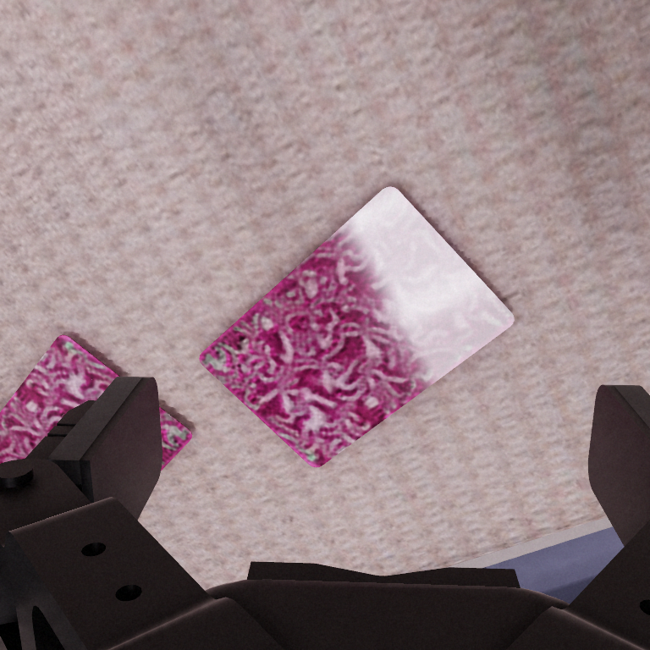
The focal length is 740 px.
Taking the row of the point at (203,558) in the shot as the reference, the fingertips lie above it.
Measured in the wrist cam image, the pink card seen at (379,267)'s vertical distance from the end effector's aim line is 1.3 centimetres up.
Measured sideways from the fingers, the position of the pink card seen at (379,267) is 0.3 centimetres right.
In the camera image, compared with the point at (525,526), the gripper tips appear higher.
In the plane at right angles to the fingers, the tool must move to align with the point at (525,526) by 5.6 centimetres right and 8.2 centimetres down.
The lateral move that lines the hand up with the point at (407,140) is 1.0 centimetres right.
